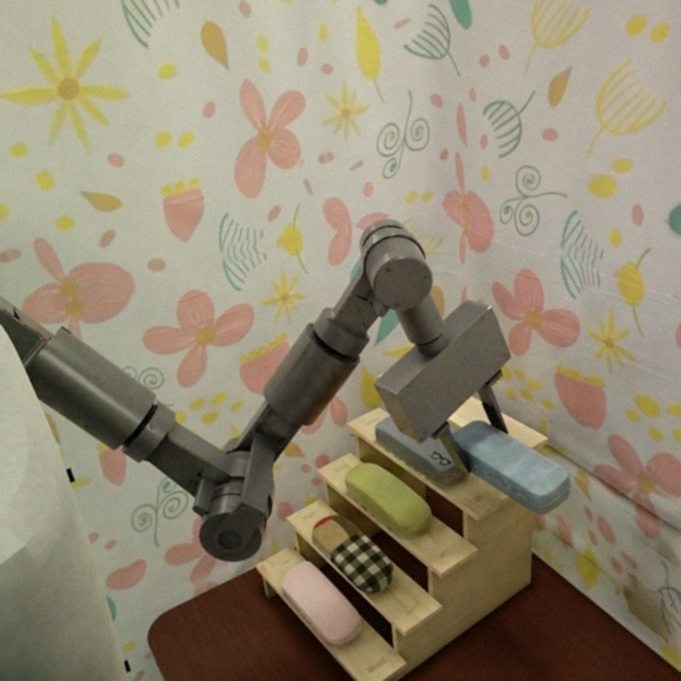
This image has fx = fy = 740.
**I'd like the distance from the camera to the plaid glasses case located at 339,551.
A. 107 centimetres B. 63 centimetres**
A

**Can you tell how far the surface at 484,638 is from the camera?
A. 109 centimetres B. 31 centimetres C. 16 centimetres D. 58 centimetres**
A

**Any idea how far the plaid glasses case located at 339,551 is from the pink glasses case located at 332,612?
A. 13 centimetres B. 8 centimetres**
B

